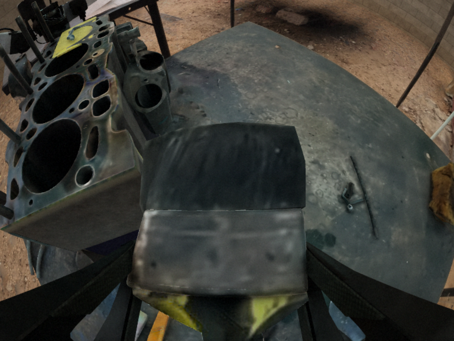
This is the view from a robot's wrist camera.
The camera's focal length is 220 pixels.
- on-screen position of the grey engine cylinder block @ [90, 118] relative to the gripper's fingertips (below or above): above
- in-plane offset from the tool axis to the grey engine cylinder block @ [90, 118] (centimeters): left: 11.4, then up: 5.0
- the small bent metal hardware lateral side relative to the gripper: right
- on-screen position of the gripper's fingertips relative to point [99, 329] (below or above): above
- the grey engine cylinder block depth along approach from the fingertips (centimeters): 10.0
